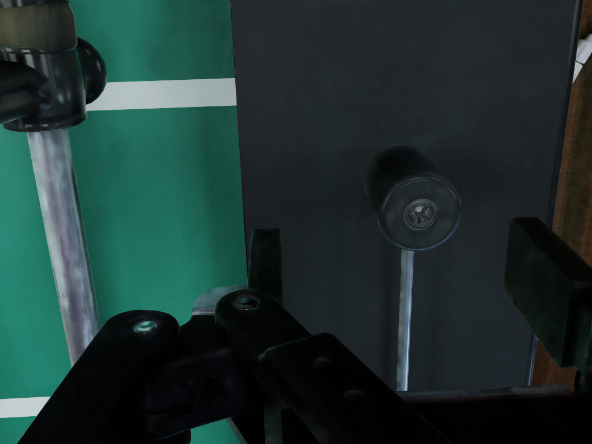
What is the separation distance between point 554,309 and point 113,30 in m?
0.255

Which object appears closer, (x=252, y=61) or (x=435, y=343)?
(x=252, y=61)

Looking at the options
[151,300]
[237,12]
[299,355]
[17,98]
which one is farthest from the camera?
[151,300]

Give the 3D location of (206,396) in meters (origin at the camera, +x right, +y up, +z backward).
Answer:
(-0.017, -0.033, -0.123)

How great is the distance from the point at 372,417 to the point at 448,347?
0.605 ft

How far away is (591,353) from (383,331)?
145mm

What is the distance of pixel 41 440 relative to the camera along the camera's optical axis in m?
0.088

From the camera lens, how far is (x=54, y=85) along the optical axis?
238 millimetres

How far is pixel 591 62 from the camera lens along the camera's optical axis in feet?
3.544

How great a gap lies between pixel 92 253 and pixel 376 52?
21.7 centimetres

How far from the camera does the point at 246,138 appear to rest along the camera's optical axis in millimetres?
222

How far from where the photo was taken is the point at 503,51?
21.5 cm

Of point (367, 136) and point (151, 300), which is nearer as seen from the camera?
point (367, 136)

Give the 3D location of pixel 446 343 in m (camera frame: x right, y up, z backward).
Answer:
(0.060, -0.049, -0.258)

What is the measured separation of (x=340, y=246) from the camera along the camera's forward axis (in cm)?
24.0

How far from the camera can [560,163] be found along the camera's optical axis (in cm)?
23.3

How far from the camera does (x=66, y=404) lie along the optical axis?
9.5 cm
